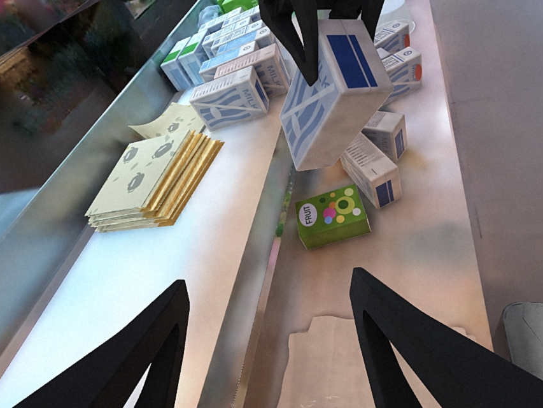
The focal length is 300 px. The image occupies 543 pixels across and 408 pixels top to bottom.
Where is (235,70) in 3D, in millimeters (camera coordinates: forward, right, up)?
(463, -56, 203)

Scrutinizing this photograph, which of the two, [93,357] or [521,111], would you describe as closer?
[93,357]

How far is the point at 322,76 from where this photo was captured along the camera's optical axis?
0.20 metres

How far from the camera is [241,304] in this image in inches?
11.13

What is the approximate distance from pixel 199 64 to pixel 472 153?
125.0cm

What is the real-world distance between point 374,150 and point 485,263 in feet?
2.99

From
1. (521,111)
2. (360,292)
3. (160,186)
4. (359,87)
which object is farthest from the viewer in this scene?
(521,111)

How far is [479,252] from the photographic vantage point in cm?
107.6

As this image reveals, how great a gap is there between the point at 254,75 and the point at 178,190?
0.20 m

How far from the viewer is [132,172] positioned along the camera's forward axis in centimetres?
45.0

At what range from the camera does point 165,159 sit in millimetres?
434

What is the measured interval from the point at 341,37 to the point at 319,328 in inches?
11.67

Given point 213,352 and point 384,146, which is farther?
point 384,146

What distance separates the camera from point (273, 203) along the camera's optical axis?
34.7 centimetres

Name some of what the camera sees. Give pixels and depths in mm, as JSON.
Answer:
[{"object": "green carton", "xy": [323, 222], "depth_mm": 409}, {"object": "cream paper bags", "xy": [142, 169], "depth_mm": 443}, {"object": "white carton", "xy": [349, 62], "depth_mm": 195}]

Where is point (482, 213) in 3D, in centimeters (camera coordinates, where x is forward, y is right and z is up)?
(115.5, 80.0, -3.5)

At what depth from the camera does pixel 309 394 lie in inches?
12.35

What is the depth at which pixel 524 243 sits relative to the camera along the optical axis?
1.03m
